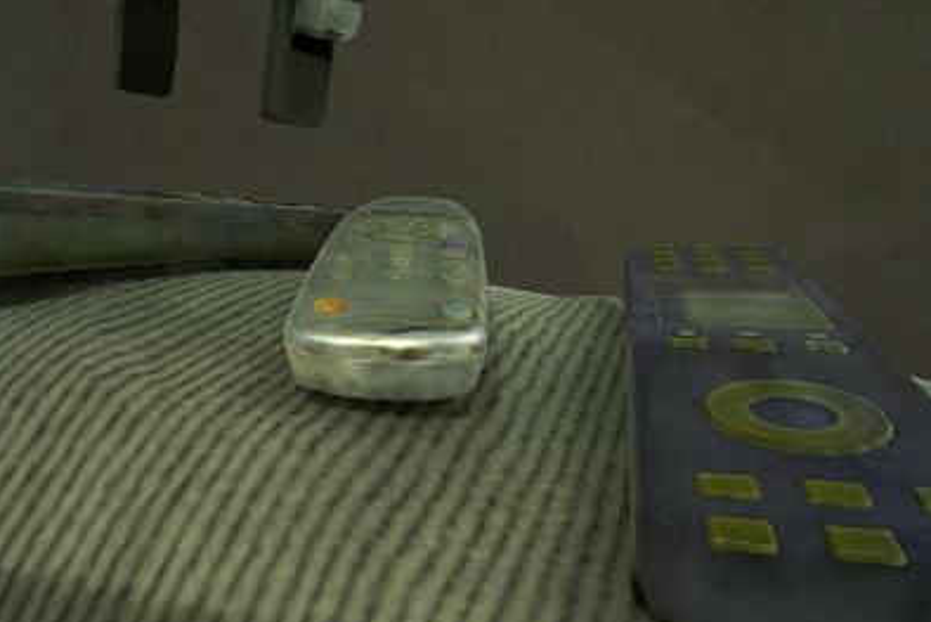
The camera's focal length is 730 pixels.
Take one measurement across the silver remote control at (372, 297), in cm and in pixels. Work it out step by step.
Physical size ≈ 4.4 cm
Endpoints: (295, 297), (488, 297)
Apparent size = 488 - 295 = 193 px
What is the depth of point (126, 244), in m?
0.210
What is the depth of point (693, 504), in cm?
10.1
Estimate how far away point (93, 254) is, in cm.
20.6
